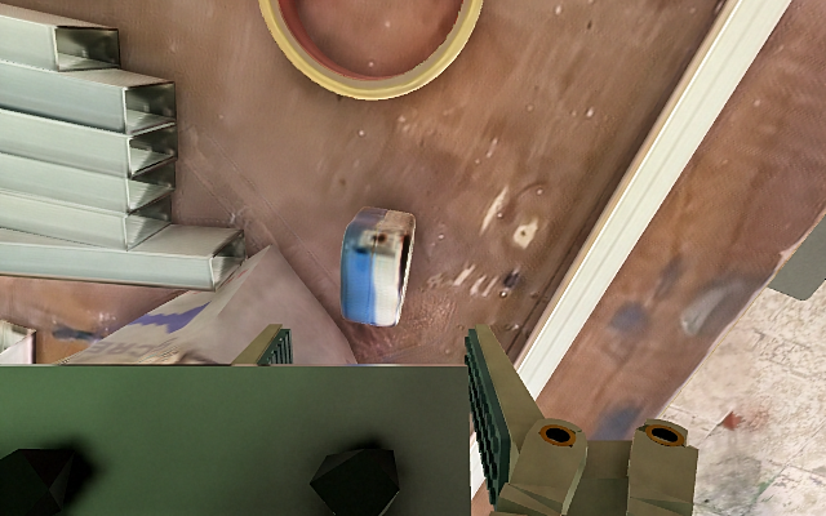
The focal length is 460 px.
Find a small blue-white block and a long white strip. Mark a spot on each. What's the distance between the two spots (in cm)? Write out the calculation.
Small blue-white block: at (373, 235), depth ≈ 19.3 cm
Long white strip: at (744, 30), depth ≈ 19.0 cm
Gap across the image ≈ 17.4 cm
Depth gap = 19.3 - 19.0 = 0.3 cm
Total distance = √(gap across the image² + depth gap²) = √(17.4² + 0.3²) = 17.4 cm
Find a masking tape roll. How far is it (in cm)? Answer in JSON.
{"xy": [331, 76], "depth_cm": 19.8}
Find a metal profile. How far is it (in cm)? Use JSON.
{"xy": [81, 185], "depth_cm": 21.0}
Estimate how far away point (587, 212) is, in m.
0.240
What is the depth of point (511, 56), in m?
0.212
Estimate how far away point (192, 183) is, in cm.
25.0
